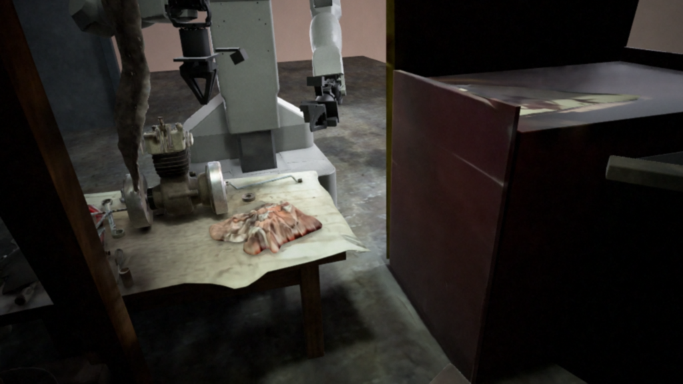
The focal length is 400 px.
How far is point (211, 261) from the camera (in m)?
0.81
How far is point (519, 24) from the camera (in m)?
1.07
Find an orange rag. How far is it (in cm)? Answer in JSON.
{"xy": [257, 230], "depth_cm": 85.8}
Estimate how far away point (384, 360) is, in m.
0.96
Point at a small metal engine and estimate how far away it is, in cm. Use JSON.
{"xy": [164, 147], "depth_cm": 85.1}
